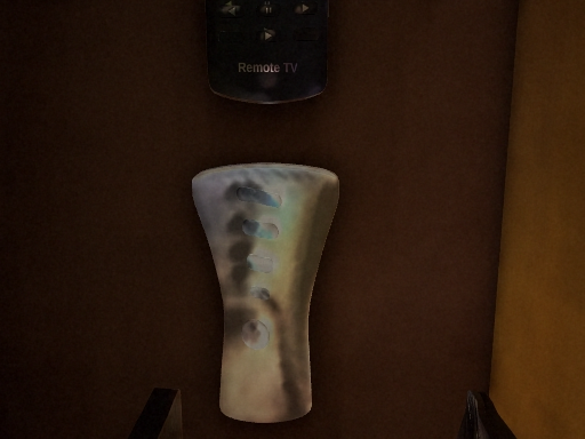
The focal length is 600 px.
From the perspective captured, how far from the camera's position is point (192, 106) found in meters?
0.270

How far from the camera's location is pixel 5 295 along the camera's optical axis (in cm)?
28.5

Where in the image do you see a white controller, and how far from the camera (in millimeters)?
(277,201), 255 millimeters

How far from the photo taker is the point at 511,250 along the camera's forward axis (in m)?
0.270

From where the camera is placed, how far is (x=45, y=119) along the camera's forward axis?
27.1 cm

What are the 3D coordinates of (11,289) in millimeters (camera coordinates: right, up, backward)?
(-134, -34, -284)

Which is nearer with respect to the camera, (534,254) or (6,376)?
(534,254)

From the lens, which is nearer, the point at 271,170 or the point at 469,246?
the point at 271,170

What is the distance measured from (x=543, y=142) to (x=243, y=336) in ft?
0.492

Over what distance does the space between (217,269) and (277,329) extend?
0.038m

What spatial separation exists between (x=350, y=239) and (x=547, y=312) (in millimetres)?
92

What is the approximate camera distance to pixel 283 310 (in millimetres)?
265

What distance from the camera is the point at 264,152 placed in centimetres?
27.4

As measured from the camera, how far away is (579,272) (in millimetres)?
206

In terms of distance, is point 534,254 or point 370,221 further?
point 370,221

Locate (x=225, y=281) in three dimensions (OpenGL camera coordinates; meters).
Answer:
(-0.030, -0.028, -0.264)

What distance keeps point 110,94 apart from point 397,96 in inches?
5.11

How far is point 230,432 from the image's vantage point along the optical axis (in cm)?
29.9
